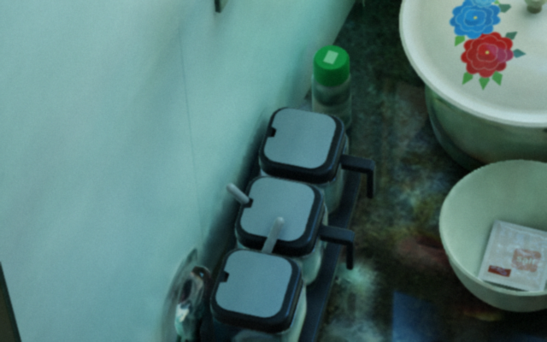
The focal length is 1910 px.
Is the spice box at x=295, y=159 less than 3.6 metres out from the lens? Return a boolean.
True
From the camera's point of view, is pixel x=279, y=228 more than 1 metre away? Return a boolean.
True
Give the depth of pixel x=511, y=262 relative to the camera. Answer in m. No need to be exact. Answer in a sentence.
The distance from the camera to pixel x=511, y=262 comes out to 1.9 metres.
the depth at pixel x=452, y=310 (m)? No need to be exact. Tell me briefly.
Measured from the camera, pixel x=452, y=310 is 1.9 metres away.
depth from camera for pixel x=331, y=337
Answer in m. No need to be exact. Answer in a sentence.
As far as I can tell, pixel x=331, y=337 is 1.9 metres from the camera.
